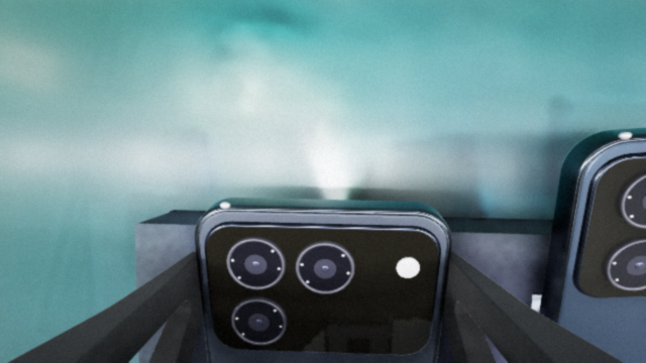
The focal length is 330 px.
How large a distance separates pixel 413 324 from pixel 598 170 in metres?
0.066

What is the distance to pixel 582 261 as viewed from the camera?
0.095m

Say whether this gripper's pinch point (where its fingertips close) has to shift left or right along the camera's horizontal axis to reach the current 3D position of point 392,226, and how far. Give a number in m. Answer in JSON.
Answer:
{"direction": "right", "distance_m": 0.020}

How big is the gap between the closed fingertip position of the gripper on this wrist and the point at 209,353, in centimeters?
4.8

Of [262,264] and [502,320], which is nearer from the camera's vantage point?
[502,320]

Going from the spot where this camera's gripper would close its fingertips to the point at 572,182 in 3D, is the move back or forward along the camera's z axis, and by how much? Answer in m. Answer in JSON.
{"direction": "back", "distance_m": 0.018}

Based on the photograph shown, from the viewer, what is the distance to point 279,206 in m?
0.096

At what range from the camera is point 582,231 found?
0.092 metres

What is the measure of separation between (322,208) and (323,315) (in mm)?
34

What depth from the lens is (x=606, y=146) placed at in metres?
0.085

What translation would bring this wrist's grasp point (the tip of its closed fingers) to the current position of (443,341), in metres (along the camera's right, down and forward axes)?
(0.050, 0.039, 0.030)

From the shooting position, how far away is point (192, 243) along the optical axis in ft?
0.370

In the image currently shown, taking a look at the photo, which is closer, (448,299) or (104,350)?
(104,350)

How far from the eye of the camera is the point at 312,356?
0.356ft

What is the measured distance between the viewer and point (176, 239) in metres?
0.113

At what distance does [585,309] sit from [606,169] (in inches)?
1.77

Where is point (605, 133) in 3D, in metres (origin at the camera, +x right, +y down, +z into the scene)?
(0.076, -0.013, 0.089)

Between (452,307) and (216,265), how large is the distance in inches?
2.76

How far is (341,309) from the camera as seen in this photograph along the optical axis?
0.102 metres

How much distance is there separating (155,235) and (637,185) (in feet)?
0.465

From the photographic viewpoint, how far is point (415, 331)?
0.103 m

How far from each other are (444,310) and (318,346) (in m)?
0.041

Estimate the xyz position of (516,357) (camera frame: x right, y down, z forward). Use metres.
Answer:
(0.038, 0.034, 0.065)

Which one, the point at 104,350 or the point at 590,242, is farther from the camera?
the point at 590,242

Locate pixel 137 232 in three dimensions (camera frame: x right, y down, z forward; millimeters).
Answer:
(-63, 17, 113)
